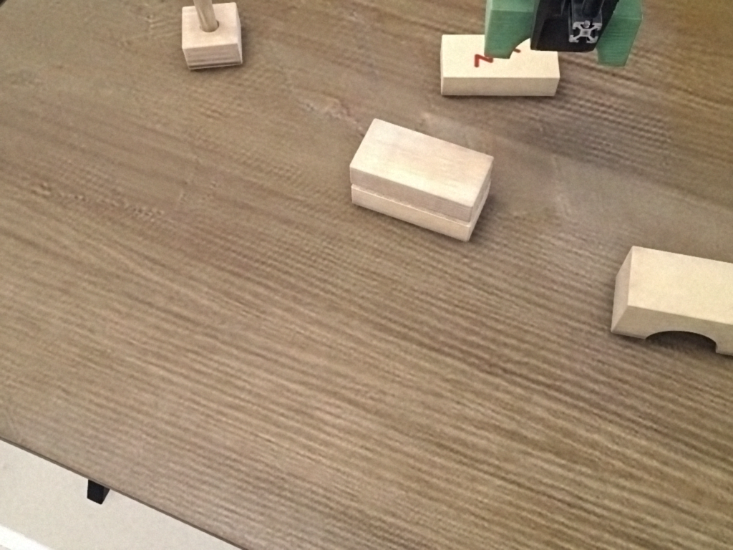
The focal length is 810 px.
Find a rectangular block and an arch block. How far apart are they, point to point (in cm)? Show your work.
Rectangular block: at (410, 159), depth ≈ 37.5 cm
Arch block: at (703, 292), depth ≈ 34.2 cm
Gap across the image ≈ 13.6 cm
Depth gap = 37.5 - 34.2 = 3.3 cm
Distance = sqrt(gap across the image^2 + depth gap^2) = sqrt(13.6^2 + 3.3^2) = 14.0 cm
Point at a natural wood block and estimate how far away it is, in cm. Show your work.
Pixel: (205, 44)
Edges: (181, 38), (241, 33)
Size in the image = sqrt((241 - 181)^2 + (38 - 33)^2) = 60 px
Physical size ≈ 3.3 cm
Distance from the camera = focal length * physical size / size in the image = 810 * 3.3 / 60 = 44.5 cm
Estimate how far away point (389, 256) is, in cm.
38.7
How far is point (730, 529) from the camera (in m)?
0.327
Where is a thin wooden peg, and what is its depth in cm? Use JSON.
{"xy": [207, 21], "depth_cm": 42.4}
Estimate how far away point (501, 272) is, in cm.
38.2
